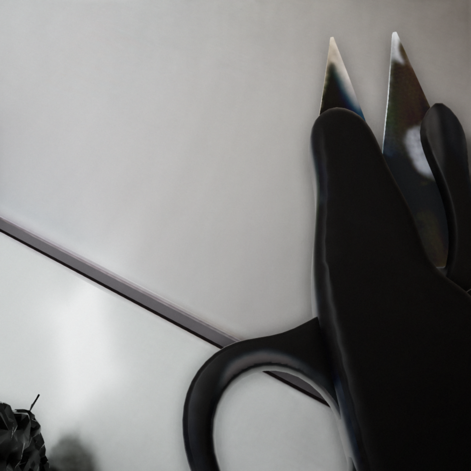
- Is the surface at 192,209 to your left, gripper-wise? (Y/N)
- Y
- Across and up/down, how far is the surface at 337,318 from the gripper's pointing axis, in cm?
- Shift 0.8 cm right and 1.9 cm up.
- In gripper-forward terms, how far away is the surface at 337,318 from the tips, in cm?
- Around 0.6 cm to go.
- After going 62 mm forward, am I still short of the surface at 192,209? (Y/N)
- N
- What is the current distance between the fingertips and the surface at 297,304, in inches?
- Roughly 1.0 in.
